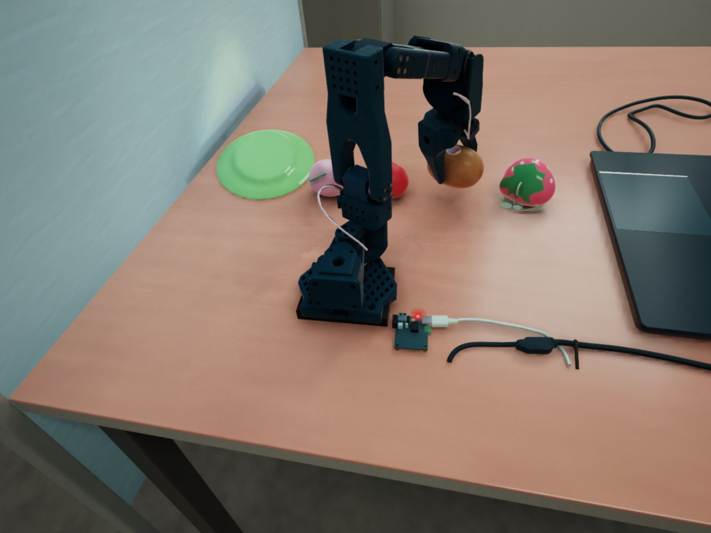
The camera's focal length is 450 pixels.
How far away from the viewer does the black cable adapter at (534, 348) sit?
434 millimeters

What's the distance from my viewpoint to the green plate at (264, 176)?
690 millimeters

So is the point at (437, 257) further from the camera than 1000 millimeters, would you say? (Y/N)
N

How far is the point at (304, 425) from me, looking through this camera?
406 millimeters

what is distance of the pink strawberry at (526, 176) to the camera
582 millimeters

What's nearer the camera in this picture, the circuit board at (406, 329) or the point at (502, 482)?
the point at (502, 482)

Hey, which is nearer the camera, the point at (289, 351) or the point at (601, 450)?
the point at (601, 450)

What distance is the point at (569, 455) from the camera at?
369 millimeters

